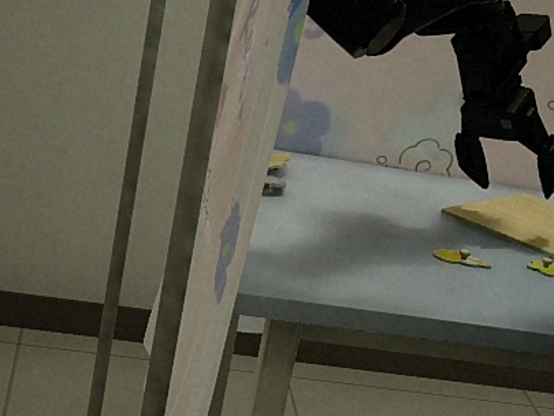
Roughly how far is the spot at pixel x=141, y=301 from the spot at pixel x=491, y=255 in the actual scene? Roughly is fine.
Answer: 5 feet
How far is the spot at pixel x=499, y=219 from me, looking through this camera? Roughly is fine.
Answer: 6 feet
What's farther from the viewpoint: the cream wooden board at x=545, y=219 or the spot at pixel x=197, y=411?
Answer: the cream wooden board at x=545, y=219
